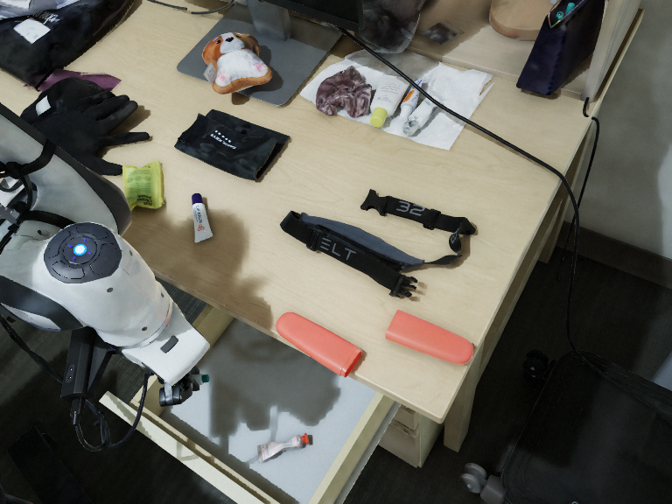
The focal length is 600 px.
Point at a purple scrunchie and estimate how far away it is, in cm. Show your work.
Pixel: (358, 101)
Edges: (318, 87), (370, 93)
Span in pixels = √((370 − 318)² + (93 − 87)²) = 52 px
Actual span ≈ 9.0 cm
Depth = focal length × actual span / span in pixels = 600 × 9.0 / 52 = 103.8 cm
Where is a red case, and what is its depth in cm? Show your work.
Pixel: (339, 361)
Edges: (279, 317), (355, 365)
Span in pixels = √((355 − 279)² + (365 − 317)²) = 90 px
Actual span ≈ 12.0 cm
Depth = focal length × actual span / span in pixels = 600 × 12.0 / 90 = 80.0 cm
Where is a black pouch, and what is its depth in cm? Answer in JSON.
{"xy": [253, 143], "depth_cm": 96.7}
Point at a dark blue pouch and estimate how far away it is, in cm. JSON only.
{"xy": [556, 59], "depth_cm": 89.9}
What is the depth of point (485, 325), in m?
0.774
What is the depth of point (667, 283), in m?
1.571
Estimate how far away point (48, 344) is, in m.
1.734
